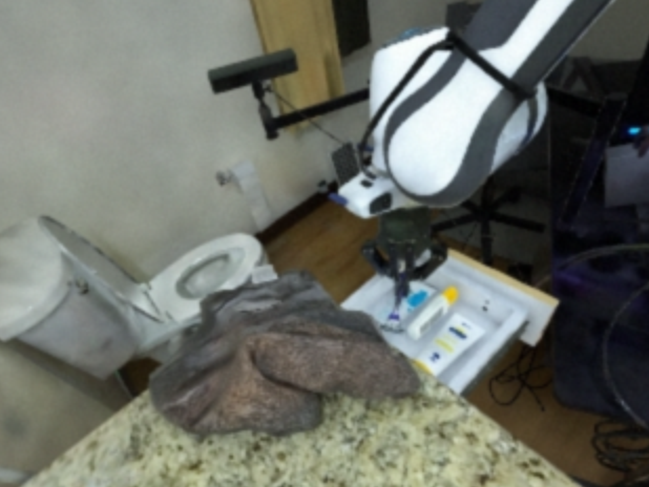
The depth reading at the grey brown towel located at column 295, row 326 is 427 millimetres.
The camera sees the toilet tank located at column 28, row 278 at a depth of 821 millimetres.
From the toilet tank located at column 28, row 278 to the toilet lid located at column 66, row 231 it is 266 millimetres.
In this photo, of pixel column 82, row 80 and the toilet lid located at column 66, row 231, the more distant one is pixel column 82, row 80.
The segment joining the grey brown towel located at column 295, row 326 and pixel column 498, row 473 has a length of 272 millimetres.
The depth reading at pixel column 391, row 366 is 375 millimetres.
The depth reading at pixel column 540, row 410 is 1101 millimetres.
